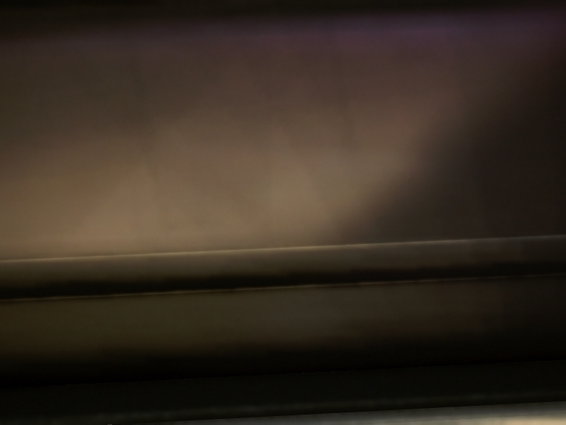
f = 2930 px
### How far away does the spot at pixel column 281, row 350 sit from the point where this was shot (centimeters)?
77.1 cm

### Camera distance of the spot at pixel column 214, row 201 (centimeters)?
72.5 cm

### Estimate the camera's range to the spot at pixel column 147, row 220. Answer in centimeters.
72.6 cm

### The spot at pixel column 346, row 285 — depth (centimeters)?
76.0 cm

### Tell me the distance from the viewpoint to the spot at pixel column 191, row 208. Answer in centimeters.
72.6 cm

